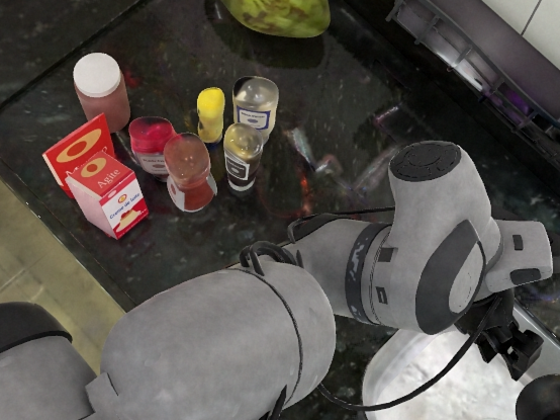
What's the depth of the reddish-brown sauce bottle at pixel (184, 157) in this frame?
(A) 122 cm (B) 179 cm

(A) 122 cm

Depth estimate for the surface at (66, 238), please.
(A) 133 cm (B) 231 cm

(A) 133 cm

How far does the camera sit from the red white carton at pixel (121, 199)?
(A) 59 cm (B) 125 cm (C) 263 cm

(B) 125 cm

Tell me the distance from the viewpoint to the black tub at pixel (546, 402).
(A) 117 cm (B) 179 cm (C) 421 cm (D) 275 cm

(A) 117 cm

How far is the yellow mustard bottle at pixel (214, 97) from me, looking through this camera?
(A) 69 cm (B) 128 cm

(B) 128 cm

